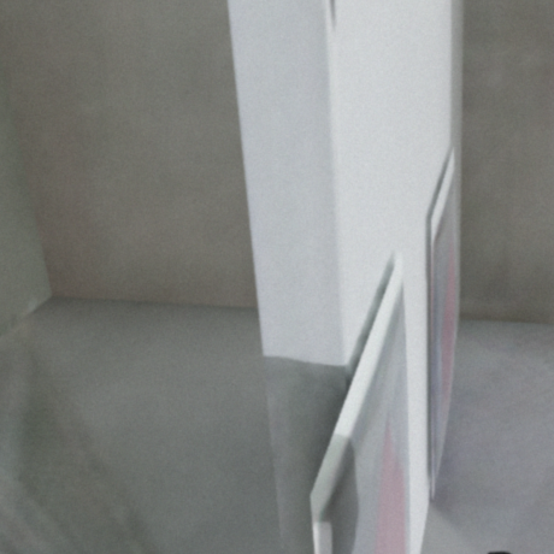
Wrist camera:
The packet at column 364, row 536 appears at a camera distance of 130 mm.
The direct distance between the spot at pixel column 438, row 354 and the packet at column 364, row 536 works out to 140 mm.
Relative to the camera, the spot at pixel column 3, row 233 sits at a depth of 447 mm.
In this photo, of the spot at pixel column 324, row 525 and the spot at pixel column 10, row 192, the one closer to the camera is the spot at pixel column 324, row 525.
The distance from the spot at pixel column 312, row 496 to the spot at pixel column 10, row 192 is 389 mm.
